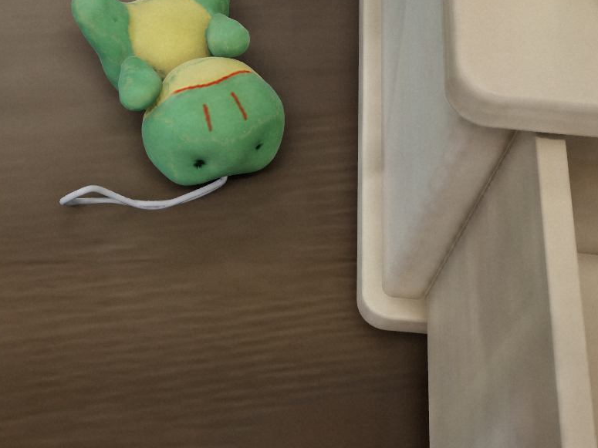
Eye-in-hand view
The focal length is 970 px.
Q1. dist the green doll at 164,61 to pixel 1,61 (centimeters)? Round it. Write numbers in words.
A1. Six centimetres.

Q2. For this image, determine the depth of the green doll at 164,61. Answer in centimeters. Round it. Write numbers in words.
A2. Twenty-seven centimetres.

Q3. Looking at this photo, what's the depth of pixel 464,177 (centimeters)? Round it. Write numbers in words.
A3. Twenty-one centimetres.

